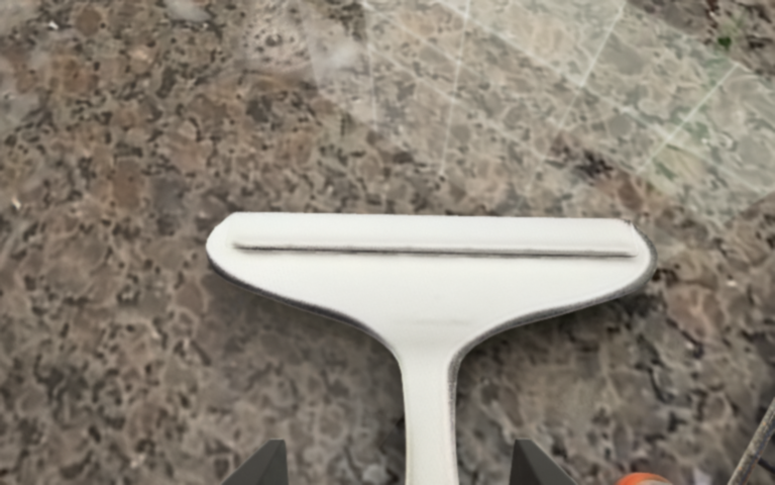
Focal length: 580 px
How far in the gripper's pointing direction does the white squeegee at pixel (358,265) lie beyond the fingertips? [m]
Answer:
0.075
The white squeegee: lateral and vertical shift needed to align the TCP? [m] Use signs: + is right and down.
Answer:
(-0.013, -0.006)
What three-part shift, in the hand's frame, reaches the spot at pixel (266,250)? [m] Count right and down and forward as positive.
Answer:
(-0.042, -0.009, +0.078)
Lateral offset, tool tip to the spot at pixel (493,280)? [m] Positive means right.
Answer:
+0.027
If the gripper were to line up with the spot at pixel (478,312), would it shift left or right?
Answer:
right
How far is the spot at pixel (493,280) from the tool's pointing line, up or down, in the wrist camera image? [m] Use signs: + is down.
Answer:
-0.003
